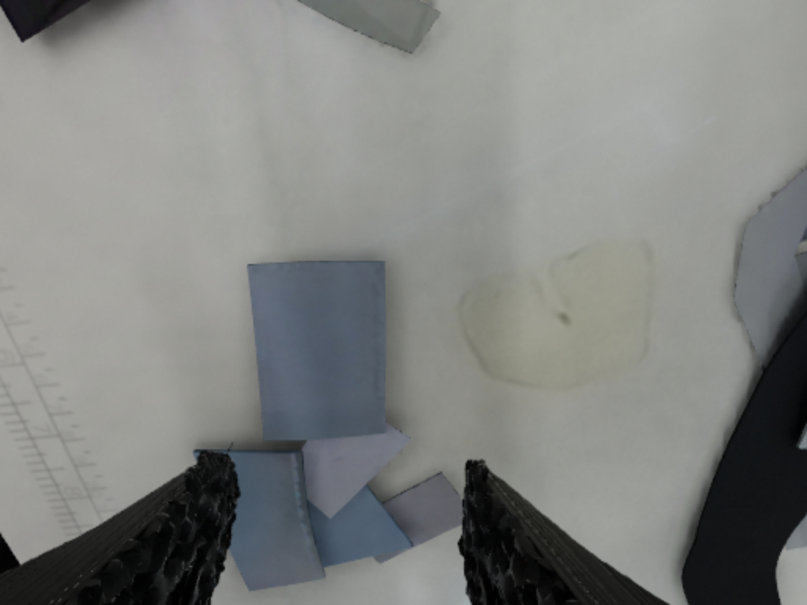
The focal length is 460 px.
(1) Gripper-to-grey curved strip at (784,289) alignment offset, please.
1. left by 11.9 cm, then up by 2.7 cm 2. left by 11.9 cm, then down by 2.7 cm 3. right by 11.9 cm, then up by 2.7 cm 4. right by 11.9 cm, then down by 2.7 cm
Solution: 3
(2) Is the spot at (324,539) higher or lower than the gripper's aim point in the wrist camera, and by what distance?
1. up by 6.4 cm 2. down by 6.4 cm
Solution: 2
(3) The black strap at (801,382), left of the hand or right of it?
1. right 2. left
Solution: 1
(4) What's the left/right, up/down, in/out move that gets the jaws onto the spot at (290,381)?
Solution: Left by 1.9 cm, then up by 0.0 cm, then forward by 4.1 cm.
